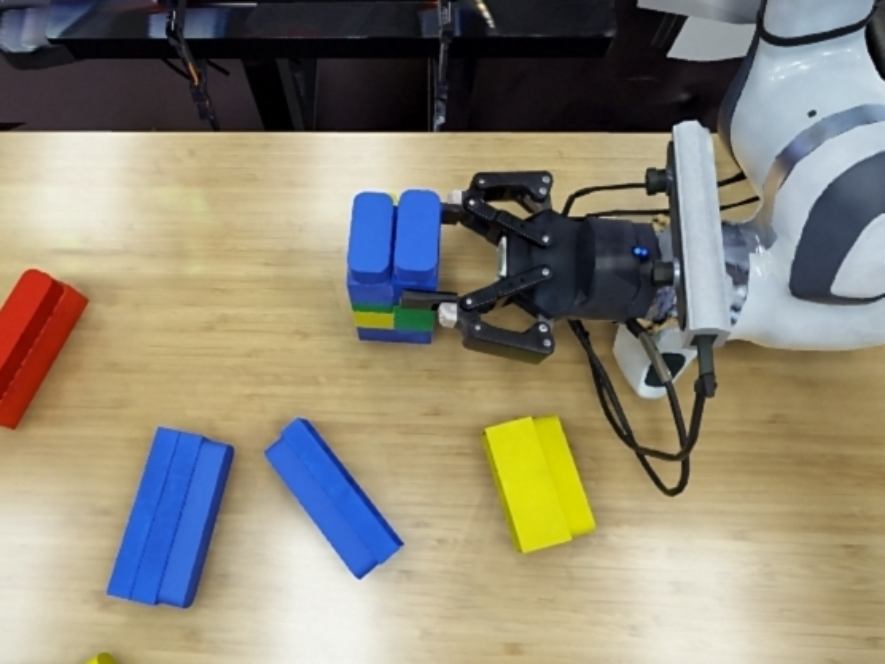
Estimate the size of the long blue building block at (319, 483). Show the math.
Actual size ≈ 12.5 cm
Opposite edges: (280, 432), (381, 563)
Apparent size = sqrt((381 - 280)^2 + (563 - 432)^2) = 165 px
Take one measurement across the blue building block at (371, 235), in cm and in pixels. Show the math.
Actual size ≈ 8.1 cm
Opposite edges: (368, 303), (374, 191)
Apparent size = sqrt((374 - 368)^2 + (303 - 191)^2) = 112 px
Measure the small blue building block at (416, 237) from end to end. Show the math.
Actual size ≈ 6.7 cm
Opposite edges: (414, 289), (419, 189)
Apparent size = sqrt((419 - 414)^2 + (289 - 189)^2) = 100 px
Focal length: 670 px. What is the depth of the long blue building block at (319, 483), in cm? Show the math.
Depth = focal length * actual size / apparent size = 670 * 12.5 / 165 = 50.8 cm
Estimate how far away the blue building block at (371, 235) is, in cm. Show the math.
Depth = focal length * actual size / apparent size = 670 * 8.1 / 112 = 48.5 cm
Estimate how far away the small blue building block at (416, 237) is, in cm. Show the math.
Depth = focal length * actual size / apparent size = 670 * 6.7 / 100 = 44.9 cm
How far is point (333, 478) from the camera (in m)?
0.513
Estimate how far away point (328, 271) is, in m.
0.606
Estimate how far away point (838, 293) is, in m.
0.415
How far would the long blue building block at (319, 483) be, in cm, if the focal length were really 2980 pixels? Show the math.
Depth = focal length * actual size / apparent size = 2980 * 12.5 / 165 = 225.8 cm
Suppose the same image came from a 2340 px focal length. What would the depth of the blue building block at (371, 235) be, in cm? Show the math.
Depth = focal length * actual size / apparent size = 2340 * 8.1 / 112 = 169.2 cm
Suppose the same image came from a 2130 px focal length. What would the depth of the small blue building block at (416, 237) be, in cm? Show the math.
Depth = focal length * actual size / apparent size = 2130 * 6.7 / 100 = 142.7 cm
